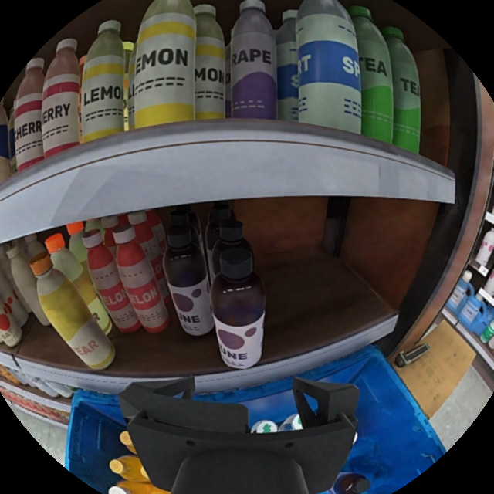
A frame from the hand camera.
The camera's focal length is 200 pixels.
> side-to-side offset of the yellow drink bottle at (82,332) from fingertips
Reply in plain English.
For the fingers to line up with the yellow drink bottle at (82,332), the hand should shift 24cm left.
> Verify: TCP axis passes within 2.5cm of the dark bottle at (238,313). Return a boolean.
false
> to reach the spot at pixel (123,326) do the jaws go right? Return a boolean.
false
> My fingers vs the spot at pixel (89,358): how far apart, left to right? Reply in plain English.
The TCP must translate sideways to align with the spot at pixel (89,358), by 25cm left.
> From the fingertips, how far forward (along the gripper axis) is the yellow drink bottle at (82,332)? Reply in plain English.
The approach depth from the fingertips to the yellow drink bottle at (82,332) is about 5cm.
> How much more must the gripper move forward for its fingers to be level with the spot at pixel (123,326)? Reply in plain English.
The approach-axis offset between the TCP and the spot at pixel (123,326) is 15cm.
